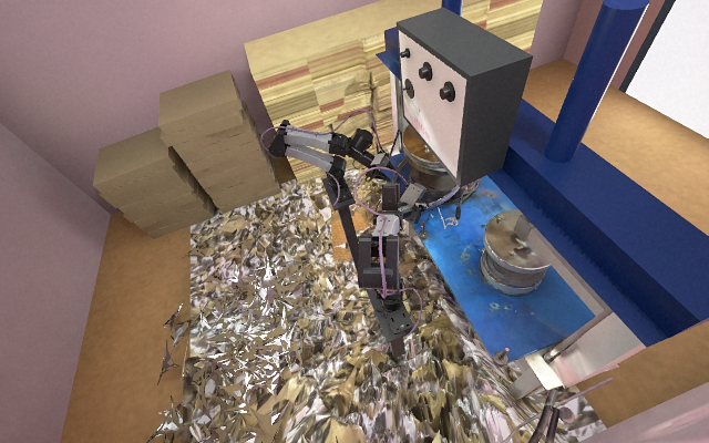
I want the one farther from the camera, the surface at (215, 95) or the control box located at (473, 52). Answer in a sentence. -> Of the pair the surface at (215, 95) and the control box located at (473, 52), the one farther out is the surface at (215, 95).
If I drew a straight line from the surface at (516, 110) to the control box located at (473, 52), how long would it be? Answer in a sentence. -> Measured point to point, the surface at (516, 110) and the control box located at (473, 52) are 153 mm apart.
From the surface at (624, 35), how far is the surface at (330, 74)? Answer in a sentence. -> The surface at (330, 74) lies at a distance from the surface at (624, 35) of about 1942 mm.
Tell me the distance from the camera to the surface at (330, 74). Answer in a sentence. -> In this image, the depth of the surface at (330, 74) is roughly 2197 mm.
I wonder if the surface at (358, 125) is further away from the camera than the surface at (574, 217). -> Yes.
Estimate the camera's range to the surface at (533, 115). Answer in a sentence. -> The surface at (533, 115) lies at roughly 805 mm from the camera.
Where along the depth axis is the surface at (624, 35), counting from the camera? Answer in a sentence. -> Relative to the camera, the surface at (624, 35) sits at a depth of 492 mm.
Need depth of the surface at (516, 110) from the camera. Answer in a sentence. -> Relative to the camera, the surface at (516, 110) sits at a depth of 678 mm.
